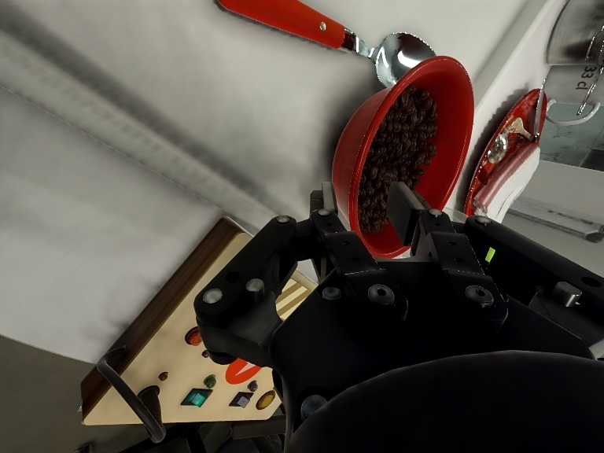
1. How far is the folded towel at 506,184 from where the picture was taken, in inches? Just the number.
19
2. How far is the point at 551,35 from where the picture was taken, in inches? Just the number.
16
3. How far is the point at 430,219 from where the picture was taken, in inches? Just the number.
5
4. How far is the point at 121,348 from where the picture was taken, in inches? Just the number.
7
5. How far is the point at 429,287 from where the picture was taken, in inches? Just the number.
3
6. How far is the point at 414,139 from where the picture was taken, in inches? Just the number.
10
